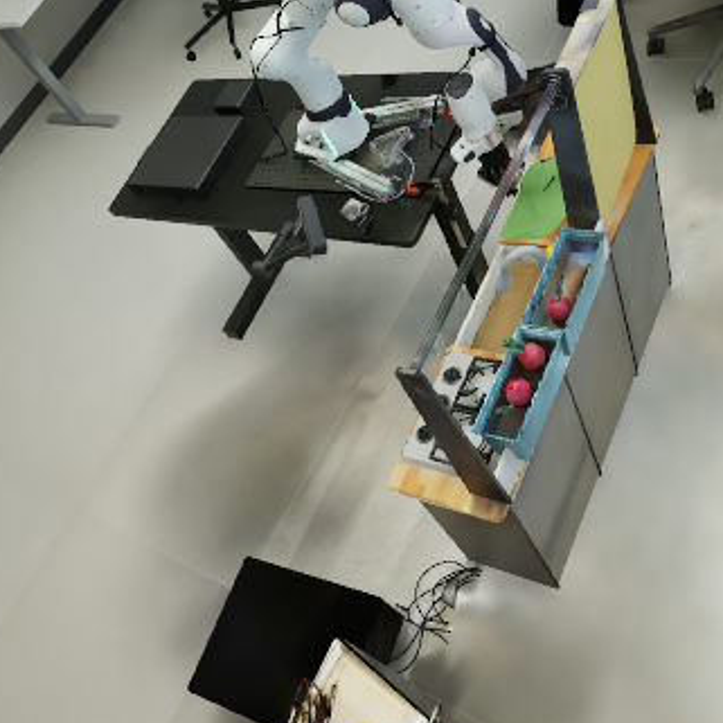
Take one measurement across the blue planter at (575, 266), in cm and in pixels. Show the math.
Physical span ≈ 23.9 cm
Opposite edges: (549, 330), (591, 229)
Apparent span = √((591 − 549)² + (330 − 229)²) = 109 px
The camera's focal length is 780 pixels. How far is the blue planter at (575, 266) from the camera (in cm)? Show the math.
Distance = focal length × physical span ÷ apparent span = 780 × 23.9 ÷ 109 = 171.0 cm
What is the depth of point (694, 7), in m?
2.941
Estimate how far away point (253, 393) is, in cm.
291.5
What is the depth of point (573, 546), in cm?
212.9
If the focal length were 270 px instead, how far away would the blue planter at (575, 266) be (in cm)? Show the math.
Distance = focal length × physical span ÷ apparent span = 270 × 23.9 ÷ 109 = 59.2 cm
